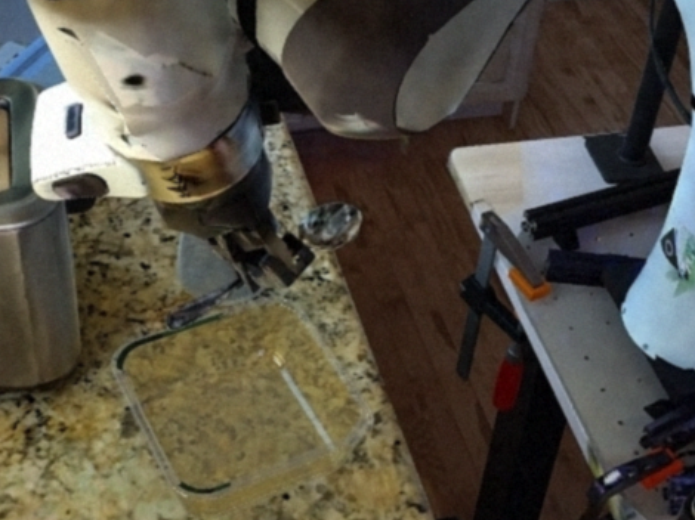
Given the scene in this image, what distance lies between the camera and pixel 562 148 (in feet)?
4.529

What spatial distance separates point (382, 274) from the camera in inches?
94.11

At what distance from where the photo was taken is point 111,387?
0.948 metres

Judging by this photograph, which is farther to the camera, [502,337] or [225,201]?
[502,337]

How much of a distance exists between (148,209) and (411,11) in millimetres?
664

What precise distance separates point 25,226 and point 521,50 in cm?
194.1

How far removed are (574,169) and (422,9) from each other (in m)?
0.894

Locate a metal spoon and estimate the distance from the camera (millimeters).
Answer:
(326, 220), 882 millimeters

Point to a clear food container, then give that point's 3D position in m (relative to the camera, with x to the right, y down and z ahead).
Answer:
[244, 438], at (-0.081, 0.140, 0.914)

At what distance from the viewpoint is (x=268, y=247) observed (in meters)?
0.700

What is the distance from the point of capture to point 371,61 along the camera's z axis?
1.622 ft

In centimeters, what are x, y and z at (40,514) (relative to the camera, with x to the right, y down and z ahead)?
(-22.6, 18.8, 85.7)

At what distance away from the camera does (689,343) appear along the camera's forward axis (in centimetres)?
105.2

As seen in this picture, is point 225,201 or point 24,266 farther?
point 24,266

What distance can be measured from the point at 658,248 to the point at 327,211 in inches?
13.70

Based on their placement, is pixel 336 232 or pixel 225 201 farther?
pixel 336 232

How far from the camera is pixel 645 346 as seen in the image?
42.79 inches

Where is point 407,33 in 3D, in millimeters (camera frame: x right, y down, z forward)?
(26, -98, 491)

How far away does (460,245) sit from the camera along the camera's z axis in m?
2.473
